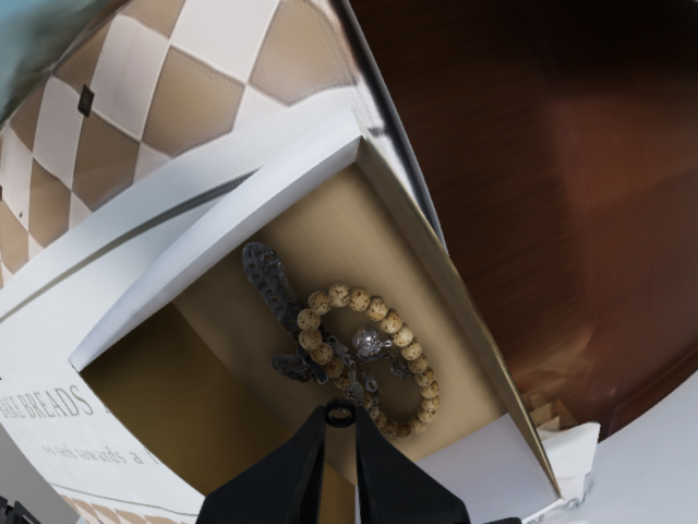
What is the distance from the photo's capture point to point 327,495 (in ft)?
0.498

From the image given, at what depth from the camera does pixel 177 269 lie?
0.218 feet

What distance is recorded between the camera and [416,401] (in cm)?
15.8

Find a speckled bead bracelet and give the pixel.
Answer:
(310, 334)

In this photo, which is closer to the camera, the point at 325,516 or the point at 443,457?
the point at 325,516

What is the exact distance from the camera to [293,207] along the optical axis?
0.132 metres

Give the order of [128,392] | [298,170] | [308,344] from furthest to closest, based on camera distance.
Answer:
1. [308,344]
2. [128,392]
3. [298,170]

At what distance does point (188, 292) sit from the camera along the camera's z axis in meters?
0.142

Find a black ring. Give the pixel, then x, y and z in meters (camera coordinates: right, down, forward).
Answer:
[352, 417], at (0.002, 0.064, 0.120)

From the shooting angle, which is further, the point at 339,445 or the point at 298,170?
the point at 339,445

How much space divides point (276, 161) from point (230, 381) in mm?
130

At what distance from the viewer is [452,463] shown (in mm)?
156

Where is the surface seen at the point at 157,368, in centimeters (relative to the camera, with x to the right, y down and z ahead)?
(-8.1, 4.5, 11.2)

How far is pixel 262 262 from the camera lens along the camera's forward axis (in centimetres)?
13.3

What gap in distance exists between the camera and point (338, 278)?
0.459 feet

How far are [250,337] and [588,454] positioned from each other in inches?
32.36

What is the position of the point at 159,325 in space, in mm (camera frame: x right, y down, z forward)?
(-88, 30, 127)

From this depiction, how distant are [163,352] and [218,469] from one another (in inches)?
2.23

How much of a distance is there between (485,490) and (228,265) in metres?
0.175
